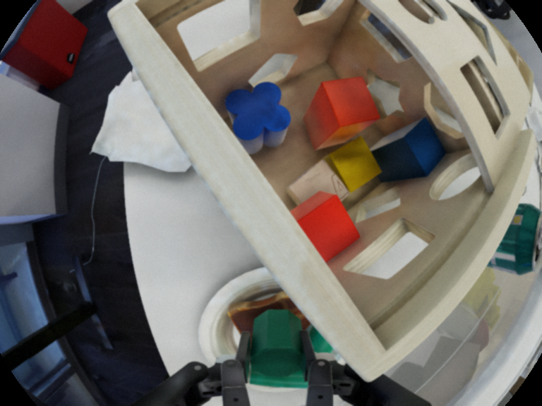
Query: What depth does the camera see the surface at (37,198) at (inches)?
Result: It's 25.2 inches away.
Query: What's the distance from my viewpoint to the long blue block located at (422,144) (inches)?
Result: 4.3 inches from the camera.
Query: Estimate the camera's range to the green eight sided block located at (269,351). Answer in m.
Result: Roughly 0.114 meters.
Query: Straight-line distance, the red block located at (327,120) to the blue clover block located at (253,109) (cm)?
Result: That's roughly 4.6 centimeters.
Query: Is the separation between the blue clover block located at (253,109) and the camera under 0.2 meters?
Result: Yep
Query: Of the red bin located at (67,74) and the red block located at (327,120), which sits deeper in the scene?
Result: It would be the red bin.
